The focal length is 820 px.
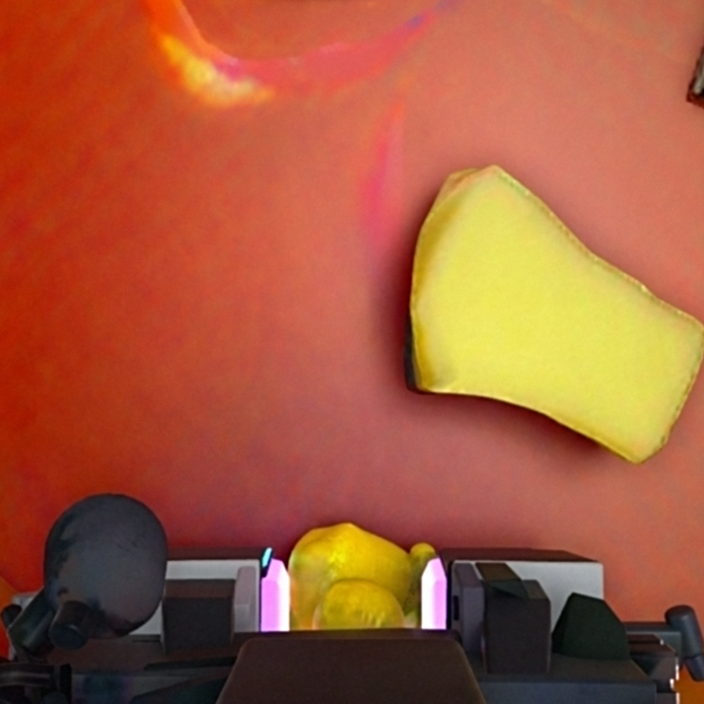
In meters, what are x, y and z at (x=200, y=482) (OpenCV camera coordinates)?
(-0.033, 0.029, 0.180)

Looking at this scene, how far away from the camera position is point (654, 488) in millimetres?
181

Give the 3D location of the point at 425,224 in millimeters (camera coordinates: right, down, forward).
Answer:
(14, -25, 158)

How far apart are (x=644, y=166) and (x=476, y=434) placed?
0.071 m

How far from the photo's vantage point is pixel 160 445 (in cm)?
18.1

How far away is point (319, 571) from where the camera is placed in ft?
0.520

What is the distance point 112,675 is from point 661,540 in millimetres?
123

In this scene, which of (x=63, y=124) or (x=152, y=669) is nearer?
(x=152, y=669)

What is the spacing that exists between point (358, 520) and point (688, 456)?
7.4cm

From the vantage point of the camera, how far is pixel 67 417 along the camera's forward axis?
0.181 meters

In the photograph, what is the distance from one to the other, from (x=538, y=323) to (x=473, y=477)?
4.1 centimetres

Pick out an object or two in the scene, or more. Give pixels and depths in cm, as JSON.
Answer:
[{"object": "yellow wedge", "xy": [479, 271], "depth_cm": 15.8}]

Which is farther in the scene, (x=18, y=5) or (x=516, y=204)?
(x=18, y=5)

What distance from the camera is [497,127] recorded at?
18.2 centimetres

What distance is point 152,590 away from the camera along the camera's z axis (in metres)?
0.105

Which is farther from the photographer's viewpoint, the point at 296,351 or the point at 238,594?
the point at 296,351

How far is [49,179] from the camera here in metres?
0.182

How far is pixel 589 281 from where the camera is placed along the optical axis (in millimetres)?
158
